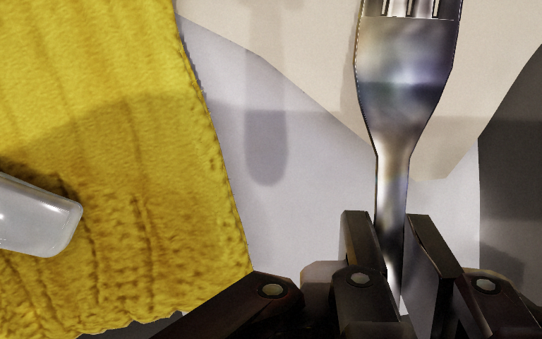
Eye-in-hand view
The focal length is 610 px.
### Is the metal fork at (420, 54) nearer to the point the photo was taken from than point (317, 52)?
yep

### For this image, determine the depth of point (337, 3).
roughly 9.8 inches

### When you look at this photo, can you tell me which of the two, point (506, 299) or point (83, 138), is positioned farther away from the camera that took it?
point (83, 138)

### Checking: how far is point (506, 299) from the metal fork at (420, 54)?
roughly 2.6 inches

